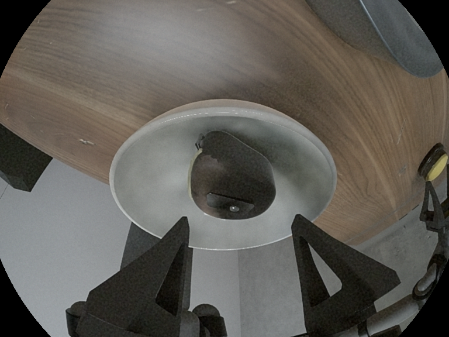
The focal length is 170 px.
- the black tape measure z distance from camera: 10 cm
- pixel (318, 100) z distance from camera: 11 cm
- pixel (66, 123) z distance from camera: 11 cm
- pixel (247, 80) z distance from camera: 10 cm
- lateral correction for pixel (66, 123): 17 cm to the left
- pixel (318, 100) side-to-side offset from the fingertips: 6 cm to the right
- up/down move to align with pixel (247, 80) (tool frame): 8 cm up
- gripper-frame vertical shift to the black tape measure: 4 cm up
